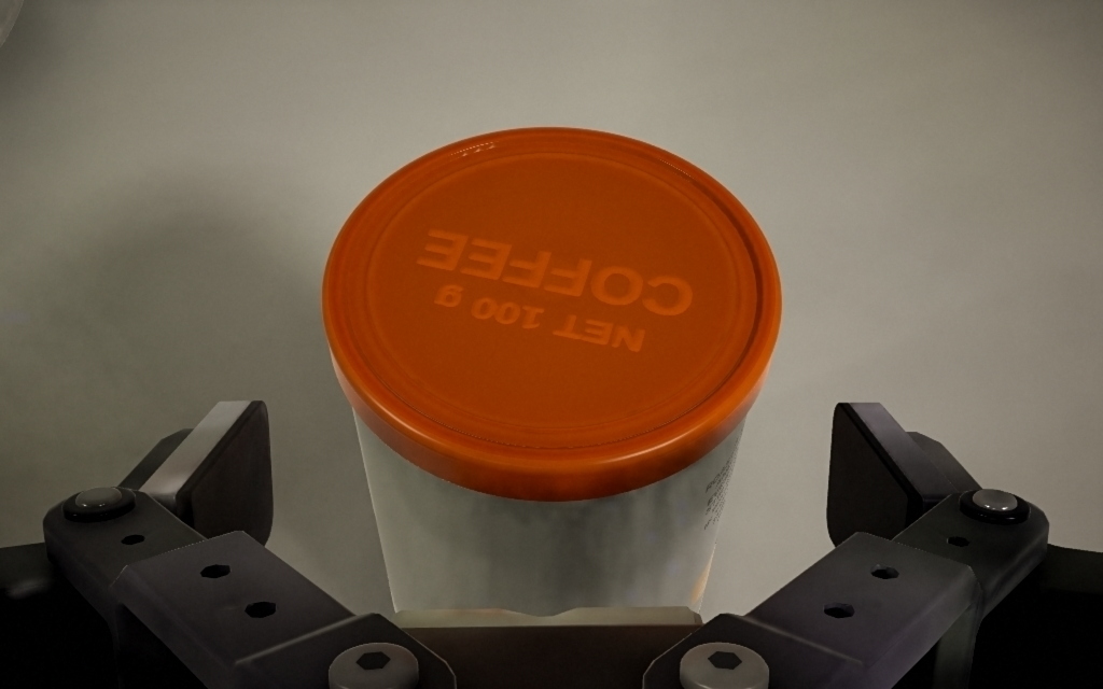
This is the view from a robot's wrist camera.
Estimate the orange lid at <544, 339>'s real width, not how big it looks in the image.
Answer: 73 millimeters
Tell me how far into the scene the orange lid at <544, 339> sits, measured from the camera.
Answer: 183 millimeters
